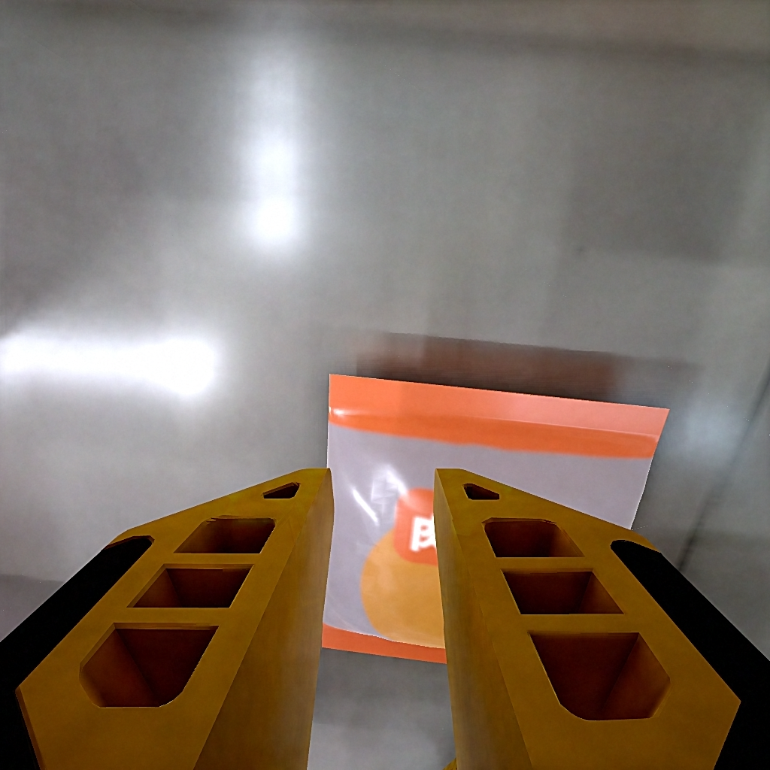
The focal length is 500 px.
Under 12 centimetres from my fingertips to point (395, 388)? Format: JSON
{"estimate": true}
In the left-right direction, how far is point (386, 584) from the fingers in centimetres? Format: JSON Positive means right.
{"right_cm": 0.1}
How far is it, along the gripper's heading, from the fingertips to point (386, 584) in centimetres? Format: JSON
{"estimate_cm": 4.6}
how far r the fingers from point (376, 489)
Answer in centimetres. Format: JSON
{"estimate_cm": 8.5}
